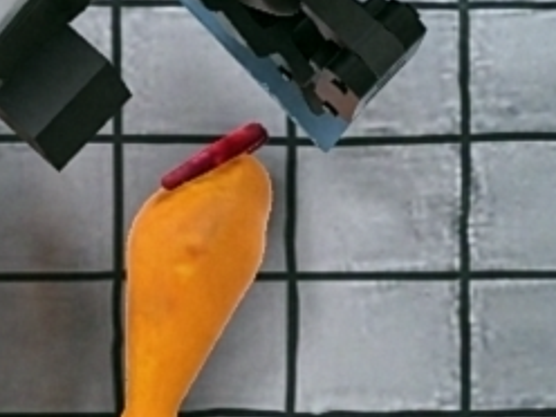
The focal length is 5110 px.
Prompt: In this picture, how far from the camera is the spot at (140,299)? A rough figure will do. Reply in plain English.
Response: I'd say 138 cm.

Prompt: More than 90 cm between the camera and the spot at (265,227)? Return a boolean.
Response: True

Prompt: From the camera's point of view, is the spot at (175,328) more than 300 cm away? Return a boolean.
Response: False

Prompt: the depth at the spot at (335,126)? A rough figure will do. Reply in plain English.
Response: It's roughly 135 cm from the lens.

Prompt: How far is the spot at (335,126) to the spot at (171,357)? A rough figure will do. Reply in plain English.
Response: Close to 8 cm.

